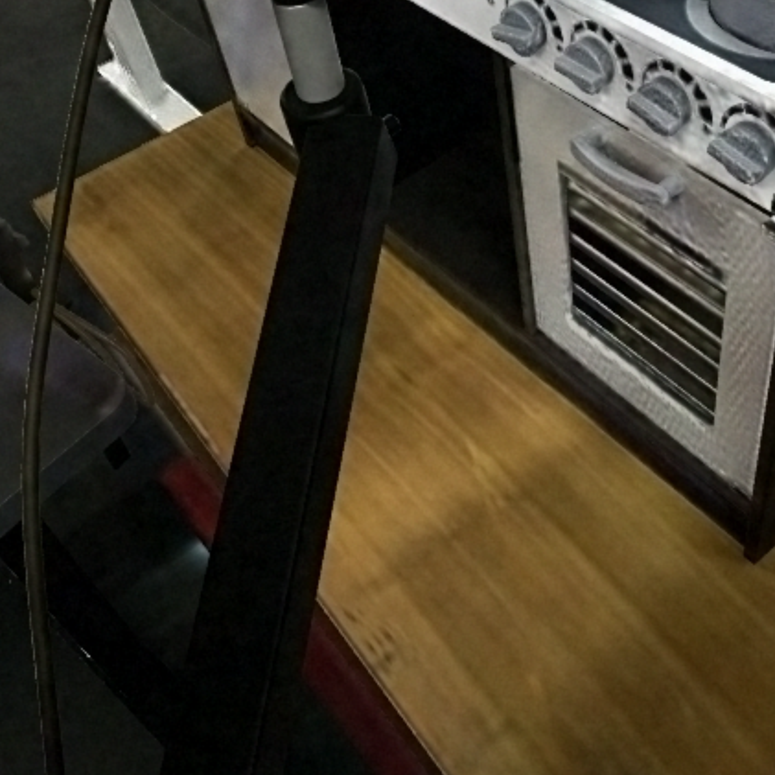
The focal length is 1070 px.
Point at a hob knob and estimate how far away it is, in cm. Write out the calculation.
Location: (652, 100)
Opposite edges: (640, 84), (682, 126)
Size in the image = √((682 - 640)² + (126 - 84)²) = 59 px
Actual size ≈ 4.1 cm
Distance = focal length · actual size / size in the image = 1070 · 4.1 / 59 = 74.4 cm
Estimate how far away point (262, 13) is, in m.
1.19
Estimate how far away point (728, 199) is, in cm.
73.3
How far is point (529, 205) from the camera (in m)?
0.97
